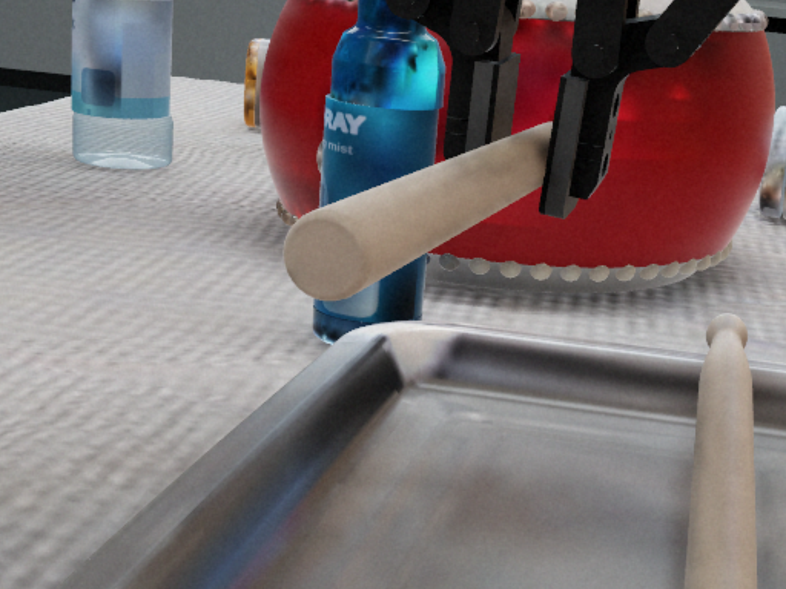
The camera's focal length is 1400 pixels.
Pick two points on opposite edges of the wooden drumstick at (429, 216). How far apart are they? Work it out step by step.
Actual size ≈ 1.5 cm
Endpoints: (408, 175), (443, 243)
Size in pixels = √((443 - 408)² + (243 - 175)²) = 76 px
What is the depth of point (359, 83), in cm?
46.5
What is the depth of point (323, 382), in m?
0.388
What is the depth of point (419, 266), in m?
0.491
